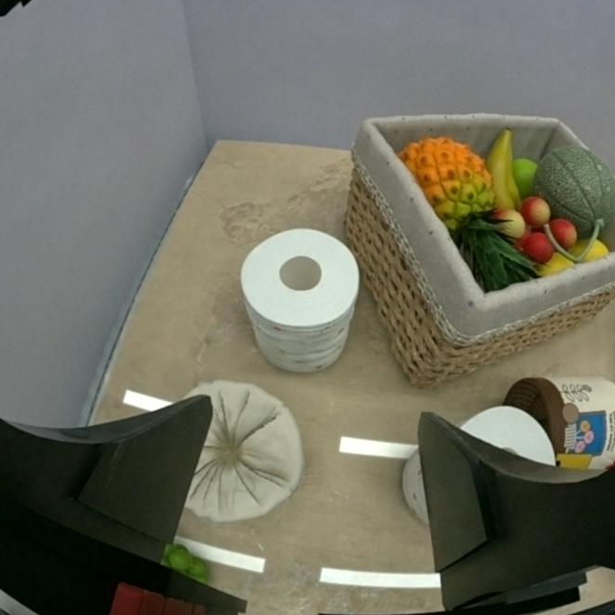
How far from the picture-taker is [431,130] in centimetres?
37.4

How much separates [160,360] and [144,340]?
3.6 centimetres

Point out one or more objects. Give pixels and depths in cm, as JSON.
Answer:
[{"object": "white toilet paper roll", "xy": [295, 283], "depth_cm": 37.4}, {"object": "round green fruit", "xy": [593, 193], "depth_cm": 30.2}]

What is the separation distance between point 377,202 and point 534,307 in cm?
18.4

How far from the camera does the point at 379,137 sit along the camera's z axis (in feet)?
1.096

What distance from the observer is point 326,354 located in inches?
14.39

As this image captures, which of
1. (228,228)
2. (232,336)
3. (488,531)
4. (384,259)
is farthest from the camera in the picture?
(228,228)

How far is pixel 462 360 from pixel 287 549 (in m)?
0.261

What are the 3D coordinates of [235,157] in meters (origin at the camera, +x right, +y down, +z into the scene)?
(-0.127, -0.264, 0.591)

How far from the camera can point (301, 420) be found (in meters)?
0.377

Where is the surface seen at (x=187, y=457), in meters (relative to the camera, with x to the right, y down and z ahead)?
(-0.044, 0.056, 0.121)

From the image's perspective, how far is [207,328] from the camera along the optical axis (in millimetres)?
429

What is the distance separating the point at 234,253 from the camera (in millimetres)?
485

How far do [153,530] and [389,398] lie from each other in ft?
1.081

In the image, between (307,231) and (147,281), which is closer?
(307,231)

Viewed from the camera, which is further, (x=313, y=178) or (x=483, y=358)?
(x=313, y=178)

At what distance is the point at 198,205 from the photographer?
1.746ft

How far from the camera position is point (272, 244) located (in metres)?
0.341
